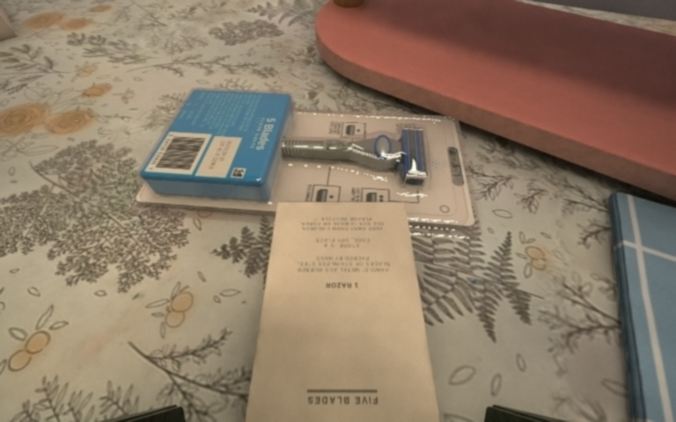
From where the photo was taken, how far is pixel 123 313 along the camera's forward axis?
13.8 centimetres

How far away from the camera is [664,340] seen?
123 millimetres

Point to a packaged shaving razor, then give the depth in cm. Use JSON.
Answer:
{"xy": [195, 170], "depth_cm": 15.4}

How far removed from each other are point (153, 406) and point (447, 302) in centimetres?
13.1

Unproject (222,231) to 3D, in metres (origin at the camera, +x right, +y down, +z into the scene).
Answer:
(-0.064, 0.011, 0.163)

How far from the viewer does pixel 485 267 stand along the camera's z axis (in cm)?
15.0

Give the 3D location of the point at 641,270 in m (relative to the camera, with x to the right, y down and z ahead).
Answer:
(0.144, 0.028, 0.141)

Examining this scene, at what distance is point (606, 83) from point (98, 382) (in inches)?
13.08

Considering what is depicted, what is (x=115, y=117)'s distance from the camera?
220mm

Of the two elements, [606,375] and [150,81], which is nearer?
[606,375]

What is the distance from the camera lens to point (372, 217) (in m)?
0.127

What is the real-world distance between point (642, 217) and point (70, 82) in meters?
0.411

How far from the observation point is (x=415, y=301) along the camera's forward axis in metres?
0.106

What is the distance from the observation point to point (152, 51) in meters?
0.276

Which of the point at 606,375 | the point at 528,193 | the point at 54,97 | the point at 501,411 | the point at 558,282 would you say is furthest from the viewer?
the point at 54,97

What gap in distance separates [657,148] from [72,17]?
0.518 metres

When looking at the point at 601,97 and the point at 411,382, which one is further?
the point at 601,97

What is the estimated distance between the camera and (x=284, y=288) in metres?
0.109
